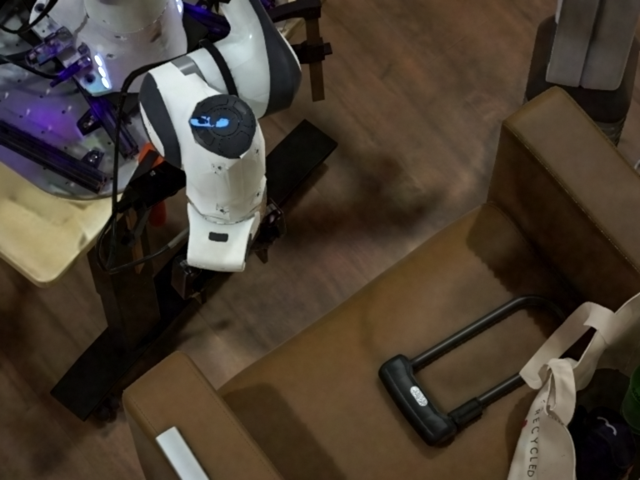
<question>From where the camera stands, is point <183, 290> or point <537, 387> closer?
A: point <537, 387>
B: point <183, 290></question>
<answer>B</answer>
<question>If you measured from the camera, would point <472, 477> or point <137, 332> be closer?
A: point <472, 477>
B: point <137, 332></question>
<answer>A</answer>
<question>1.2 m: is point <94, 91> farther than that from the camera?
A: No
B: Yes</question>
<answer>B</answer>
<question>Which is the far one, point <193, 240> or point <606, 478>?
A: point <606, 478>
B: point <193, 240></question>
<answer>A</answer>
